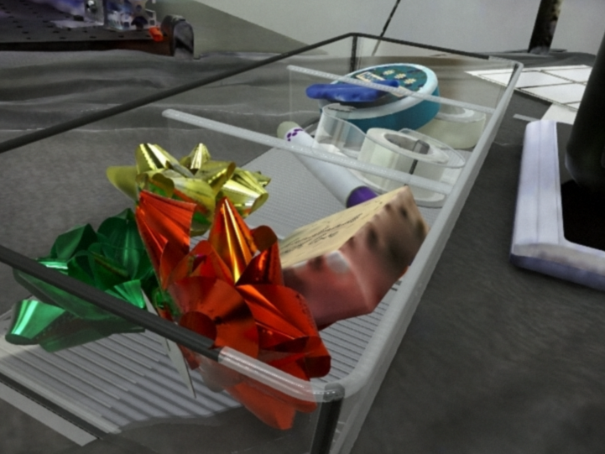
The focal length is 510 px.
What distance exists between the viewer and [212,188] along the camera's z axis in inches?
6.35

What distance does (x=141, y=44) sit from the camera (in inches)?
18.65

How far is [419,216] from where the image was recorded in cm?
16.4

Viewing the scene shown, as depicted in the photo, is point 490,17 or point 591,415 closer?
point 591,415

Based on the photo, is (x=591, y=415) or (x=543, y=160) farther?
(x=543, y=160)

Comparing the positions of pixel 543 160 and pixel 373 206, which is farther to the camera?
pixel 543 160

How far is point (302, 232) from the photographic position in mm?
181

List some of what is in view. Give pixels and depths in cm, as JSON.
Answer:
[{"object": "red bow", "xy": [234, 315], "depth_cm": 9.3}]

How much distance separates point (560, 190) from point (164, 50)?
15.10 inches

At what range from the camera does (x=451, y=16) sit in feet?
3.007

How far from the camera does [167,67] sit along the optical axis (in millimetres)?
407

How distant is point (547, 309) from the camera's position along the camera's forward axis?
0.202m

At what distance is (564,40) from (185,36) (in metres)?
0.615

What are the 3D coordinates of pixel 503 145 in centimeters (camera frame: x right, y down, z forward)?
(13.8, -5.6, 34.7)

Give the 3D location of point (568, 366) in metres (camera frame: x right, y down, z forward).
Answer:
(0.087, 0.045, 0.170)

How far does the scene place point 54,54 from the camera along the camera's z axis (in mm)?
386

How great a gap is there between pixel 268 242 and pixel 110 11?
18.44 inches

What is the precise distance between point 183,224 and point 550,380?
0.406ft
